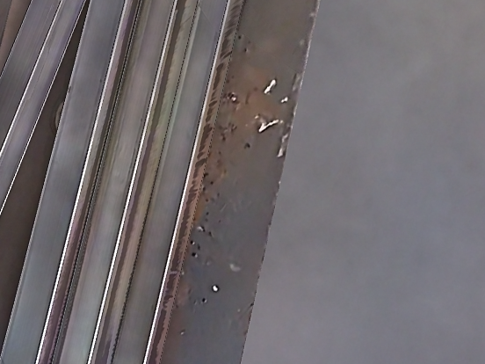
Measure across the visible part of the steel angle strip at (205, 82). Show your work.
True size ≈ 4.9 cm
Edges: (180, 77), (224, 87)
Apparent size = sqrt((224 - 180)^2 + (87 - 77)^2) = 45 px
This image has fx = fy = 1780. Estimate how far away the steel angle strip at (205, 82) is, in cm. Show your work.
Distance from the camera = focal length * true size / apparent size = 1780 * 4.9 / 45 = 193.8 cm
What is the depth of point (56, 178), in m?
1.861
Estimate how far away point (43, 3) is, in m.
1.894
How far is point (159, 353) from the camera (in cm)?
184.1
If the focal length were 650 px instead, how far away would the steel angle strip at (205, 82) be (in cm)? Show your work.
Distance from the camera = focal length * true size / apparent size = 650 * 4.9 / 45 = 70.8 cm
